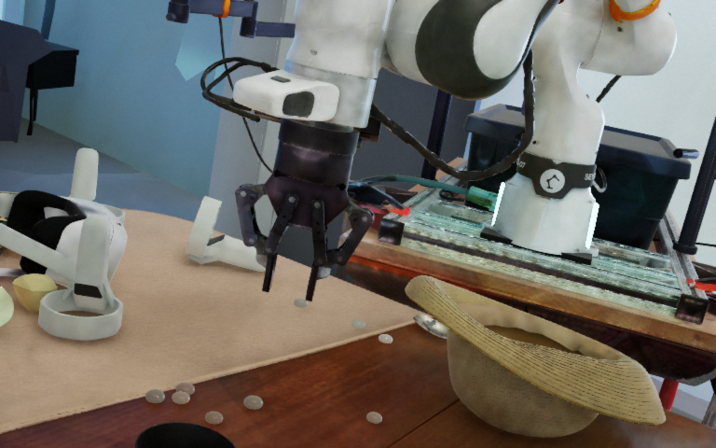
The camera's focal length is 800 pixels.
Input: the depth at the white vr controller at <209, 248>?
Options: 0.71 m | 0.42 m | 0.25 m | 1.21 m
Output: 1.21 m
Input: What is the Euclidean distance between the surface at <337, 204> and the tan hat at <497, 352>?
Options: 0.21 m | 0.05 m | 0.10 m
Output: 0.21 m
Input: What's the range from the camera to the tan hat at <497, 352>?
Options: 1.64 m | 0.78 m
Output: 0.78 m
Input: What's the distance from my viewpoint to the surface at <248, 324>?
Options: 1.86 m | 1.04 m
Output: 1.04 m
